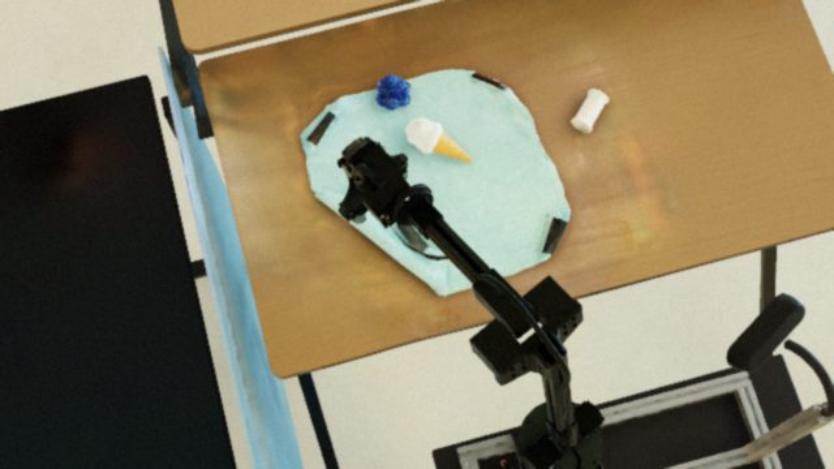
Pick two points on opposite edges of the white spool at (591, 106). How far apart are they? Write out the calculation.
True size: about 5.7 cm
Edge pixels: (578, 129), (601, 91)
Size in the image = sqrt((601 - 578)^2 + (129 - 91)^2) = 44 px
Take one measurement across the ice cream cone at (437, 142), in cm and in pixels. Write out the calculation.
True size: about 8.5 cm
Edge pixels: (409, 122), (463, 160)
Size in the image = sqrt((463 - 409)^2 + (160 - 122)^2) = 66 px
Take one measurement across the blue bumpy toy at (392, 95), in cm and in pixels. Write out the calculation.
True size: about 4.5 cm
Edge pixels: (392, 75), (392, 110)
Size in the image = 110 - 75 = 35 px
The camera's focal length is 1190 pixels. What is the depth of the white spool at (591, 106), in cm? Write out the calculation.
Distance from the camera = focal length * true size / size in the image = 1190 * 5.7 / 44 = 154.2 cm
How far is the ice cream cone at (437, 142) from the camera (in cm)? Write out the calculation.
Distance from the camera = focal length * true size / size in the image = 1190 * 8.5 / 66 = 153.3 cm
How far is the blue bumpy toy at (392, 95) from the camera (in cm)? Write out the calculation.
Distance from the camera = focal length * true size / size in the image = 1190 * 4.5 / 35 = 153.0 cm
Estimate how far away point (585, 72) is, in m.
1.572
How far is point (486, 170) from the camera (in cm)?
152.6
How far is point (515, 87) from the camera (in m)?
1.566
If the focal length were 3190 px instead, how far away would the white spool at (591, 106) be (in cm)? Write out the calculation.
Distance from the camera = focal length * true size / size in the image = 3190 * 5.7 / 44 = 413.2 cm
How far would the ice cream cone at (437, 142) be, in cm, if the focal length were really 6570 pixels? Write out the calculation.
Distance from the camera = focal length * true size / size in the image = 6570 * 8.5 / 66 = 846.1 cm
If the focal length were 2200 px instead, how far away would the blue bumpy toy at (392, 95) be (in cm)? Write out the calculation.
Distance from the camera = focal length * true size / size in the image = 2200 * 4.5 / 35 = 282.9 cm
